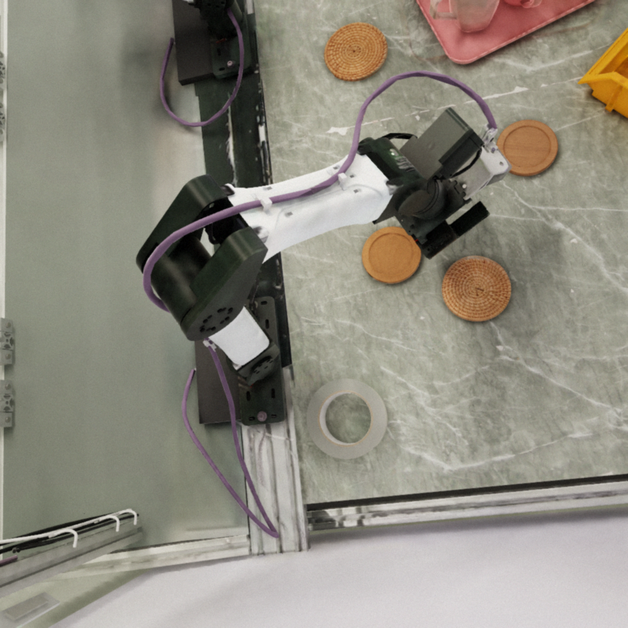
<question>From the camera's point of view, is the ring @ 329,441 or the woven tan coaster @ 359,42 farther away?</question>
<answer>the woven tan coaster</answer>
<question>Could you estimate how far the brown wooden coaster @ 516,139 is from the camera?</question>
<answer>34.7 inches</answer>
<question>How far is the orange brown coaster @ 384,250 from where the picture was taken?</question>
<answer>35.1 inches</answer>
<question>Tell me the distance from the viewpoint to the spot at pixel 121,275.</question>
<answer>39.0 inches</answer>
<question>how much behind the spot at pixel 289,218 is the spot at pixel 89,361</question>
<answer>18.6 inches</answer>
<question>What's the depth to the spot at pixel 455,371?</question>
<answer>33.3 inches</answer>
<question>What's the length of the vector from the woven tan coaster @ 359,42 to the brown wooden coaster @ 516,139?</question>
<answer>12.6 inches</answer>
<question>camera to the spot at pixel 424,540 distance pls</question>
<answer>32.0 inches</answer>
